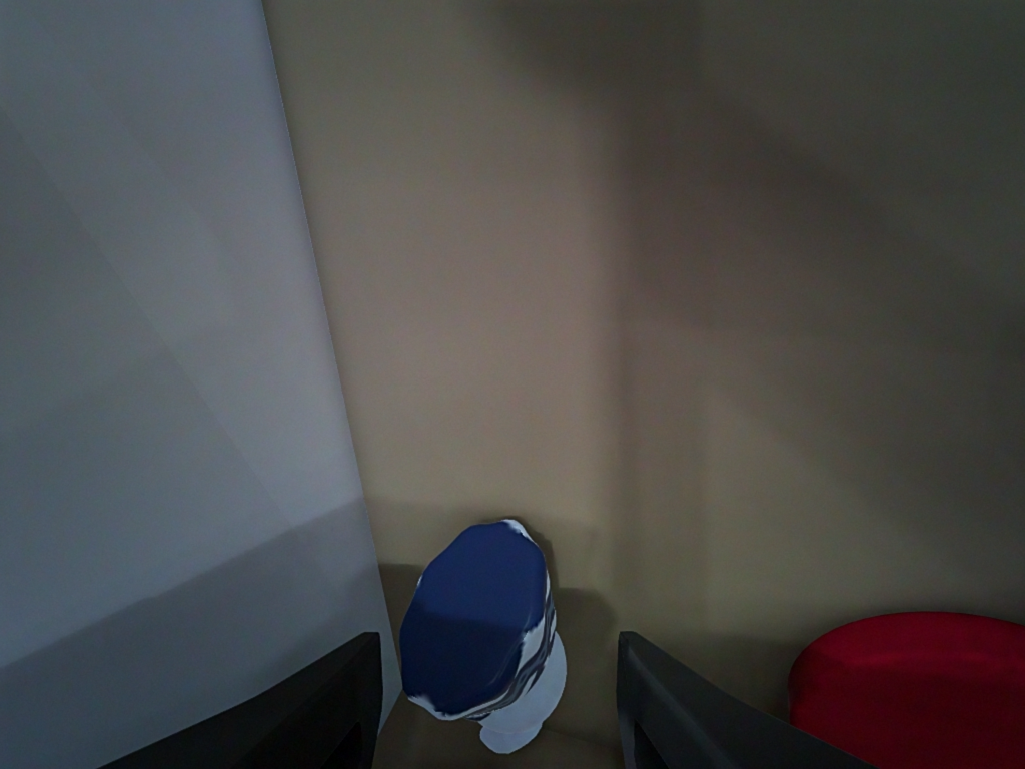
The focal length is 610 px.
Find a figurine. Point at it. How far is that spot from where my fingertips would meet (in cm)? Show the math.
Where the fingertips would meet: pixel (499, 663), depth ≈ 10.6 cm
Figurine: pixel (501, 589), depth ≈ 9.5 cm
Forward = object depth - fingertip depth = 9.5 - 10.6 = -1.1 cm
Right of the fingertips ≈ 0.1 cm
Down from the fingertips ≈ -1.7 cm
Straight-line distance = √(forward² + right² + down²) = √((-1.1)² + 0.1² + (-1.7)²) = 2.0 cm
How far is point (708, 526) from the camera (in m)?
0.093
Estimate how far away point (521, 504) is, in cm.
10.4
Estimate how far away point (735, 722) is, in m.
0.064
